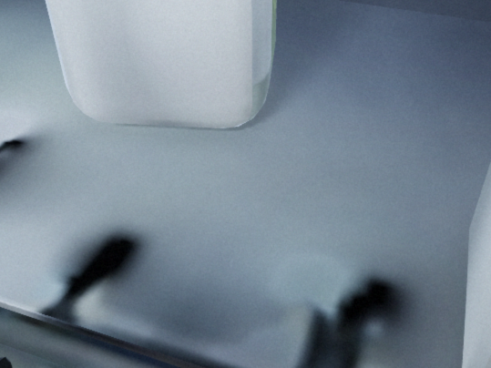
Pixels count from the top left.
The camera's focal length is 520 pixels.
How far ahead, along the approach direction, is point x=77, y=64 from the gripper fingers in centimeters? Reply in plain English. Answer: Point x=77, y=64 lies ahead of the gripper tips, along the gripper axis, by 13.1 cm.
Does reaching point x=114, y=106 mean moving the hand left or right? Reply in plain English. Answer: Compared with the jaws, point x=114, y=106 is off to the left.
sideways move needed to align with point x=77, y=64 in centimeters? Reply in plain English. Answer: In the left-right direction, point x=77, y=64 is displaced from the claw by 7.7 cm to the left.
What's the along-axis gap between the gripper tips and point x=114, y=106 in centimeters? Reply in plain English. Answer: The along-axis distance from the fingertips to point x=114, y=106 works out to 13.4 cm.
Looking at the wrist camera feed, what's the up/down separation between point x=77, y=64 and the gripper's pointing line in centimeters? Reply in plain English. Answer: In the wrist camera image, the vertical offset of point x=77, y=64 from the gripper's pointing line is 3.1 cm up.
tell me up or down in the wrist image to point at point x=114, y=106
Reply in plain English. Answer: To point right at point x=114, y=106, the image-frame shift for the gripper is up.
